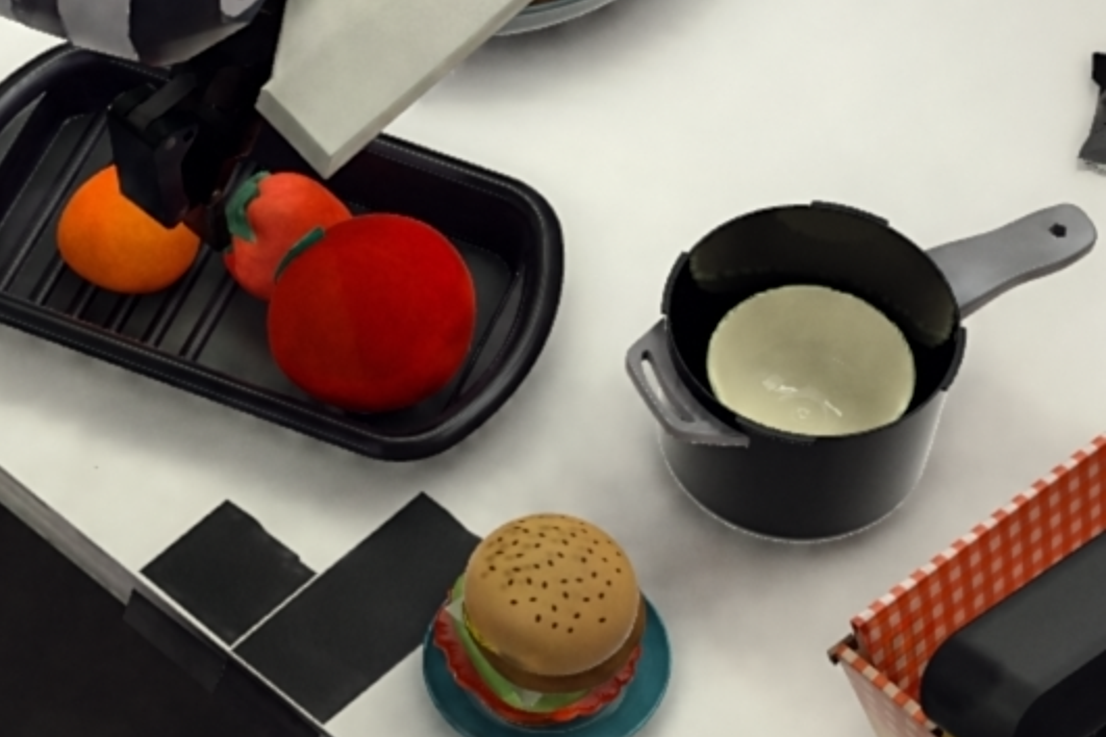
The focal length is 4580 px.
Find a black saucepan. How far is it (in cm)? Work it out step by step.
Location: (698, 434)
Endpoints: (715, 227), (945, 398)
Size in pixels = sqrt((945 - 715)**2 + (398 - 227)**2) = 287 px
Physical size ~ 11.6 cm
Distance = focal length * physical size / size in pixels = 4580 * 11.6 / 287 = 185.1 cm
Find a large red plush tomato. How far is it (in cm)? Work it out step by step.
Location: (378, 344)
Endpoints: (268, 314), (474, 314)
Size in pixels = 474 - 268 = 206 px
Physical size ~ 8.1 cm
Distance = focal length * physical size / size in pixels = 4580 * 8.1 / 206 = 180.1 cm
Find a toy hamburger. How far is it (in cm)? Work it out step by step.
Location: (559, 648)
Endpoints: (482, 701), (614, 541)
Size in pixels = sqrt((614 - 482)**2 + (701 - 541)**2) = 207 px
Physical size ~ 7.8 cm
Distance = focal length * physical size / size in pixels = 4580 * 7.8 / 207 = 172.6 cm
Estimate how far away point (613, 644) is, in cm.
170.6
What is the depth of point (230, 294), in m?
1.858
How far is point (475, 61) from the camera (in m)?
1.939
